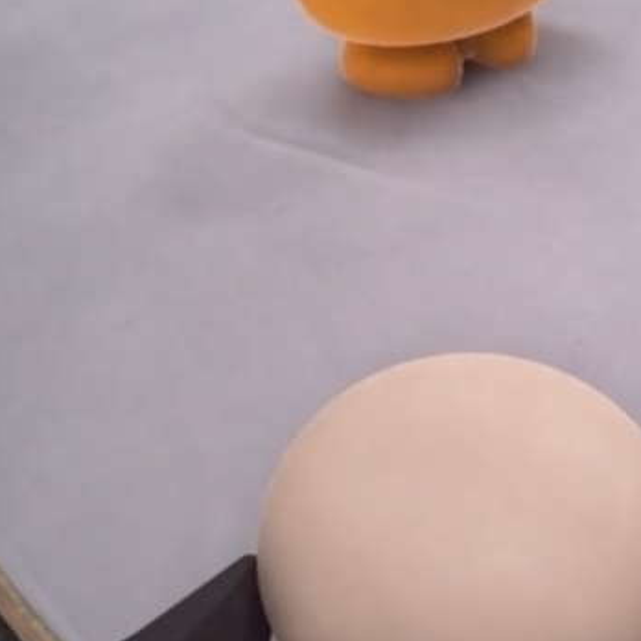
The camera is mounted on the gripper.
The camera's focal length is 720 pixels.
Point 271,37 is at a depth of 34 centimeters.
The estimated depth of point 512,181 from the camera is 23 centimeters.
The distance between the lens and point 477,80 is 28 centimeters.
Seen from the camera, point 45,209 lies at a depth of 27 centimeters.
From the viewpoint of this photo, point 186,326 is 22 centimeters away.
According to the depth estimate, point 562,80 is 27 centimeters from the camera.
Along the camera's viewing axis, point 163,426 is 19 centimeters out.
